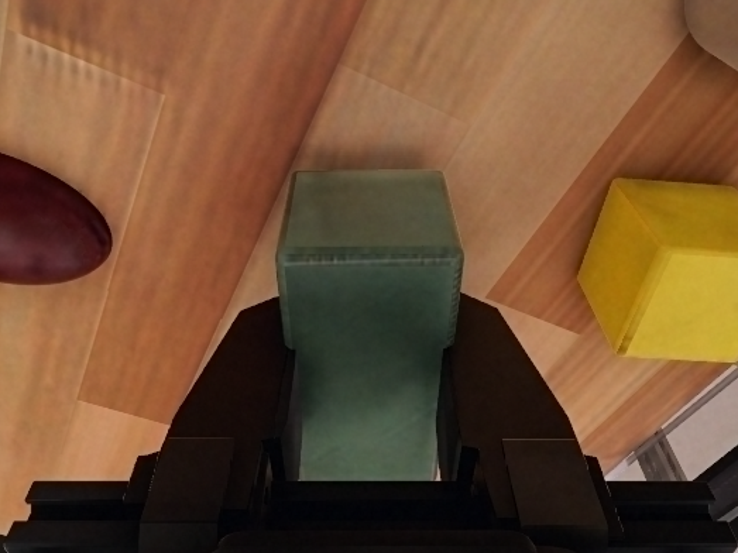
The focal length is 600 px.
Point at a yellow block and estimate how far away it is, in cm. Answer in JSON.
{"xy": [686, 282], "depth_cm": 11.9}
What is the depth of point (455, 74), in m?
0.123
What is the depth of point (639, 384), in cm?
17.8
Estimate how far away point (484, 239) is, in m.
0.147
